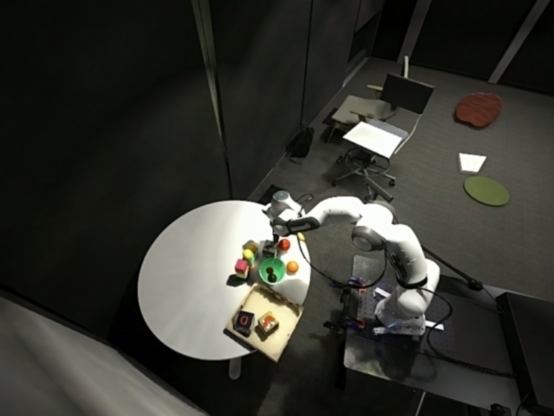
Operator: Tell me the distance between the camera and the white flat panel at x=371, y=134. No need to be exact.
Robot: around 9 ft
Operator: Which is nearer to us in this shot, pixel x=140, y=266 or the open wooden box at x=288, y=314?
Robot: the open wooden box at x=288, y=314
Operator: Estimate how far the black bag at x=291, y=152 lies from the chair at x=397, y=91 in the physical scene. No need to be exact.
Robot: around 4 ft
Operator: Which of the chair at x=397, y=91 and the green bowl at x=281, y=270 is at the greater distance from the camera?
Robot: the chair
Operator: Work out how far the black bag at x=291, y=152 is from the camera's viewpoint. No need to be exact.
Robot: around 11 ft
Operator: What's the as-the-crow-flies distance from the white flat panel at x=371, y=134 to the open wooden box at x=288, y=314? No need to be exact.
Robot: around 7 ft
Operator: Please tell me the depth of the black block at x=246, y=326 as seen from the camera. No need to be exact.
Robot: around 4 ft
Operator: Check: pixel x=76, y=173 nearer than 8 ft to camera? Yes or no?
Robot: yes
